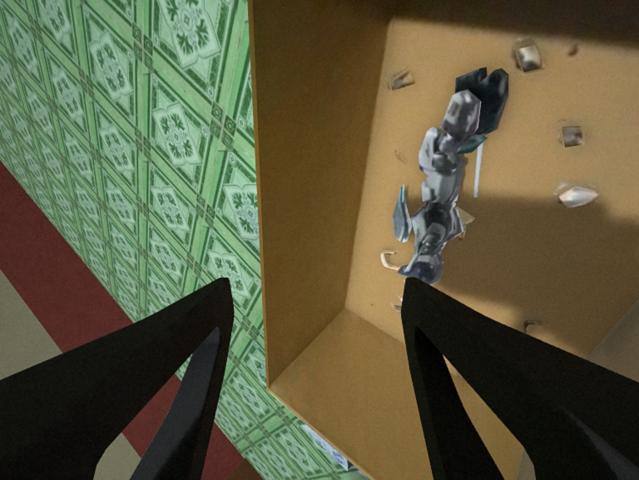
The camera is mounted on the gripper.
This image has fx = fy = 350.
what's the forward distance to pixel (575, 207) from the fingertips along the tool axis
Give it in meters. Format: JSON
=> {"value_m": 0.096}
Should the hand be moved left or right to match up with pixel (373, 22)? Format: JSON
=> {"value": "right"}
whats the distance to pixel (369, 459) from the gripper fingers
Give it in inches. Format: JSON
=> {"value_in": 8.4}
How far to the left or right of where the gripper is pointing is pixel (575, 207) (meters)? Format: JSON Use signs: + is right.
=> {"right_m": 0.143}
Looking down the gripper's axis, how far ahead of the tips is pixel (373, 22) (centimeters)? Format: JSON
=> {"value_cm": 15.4}
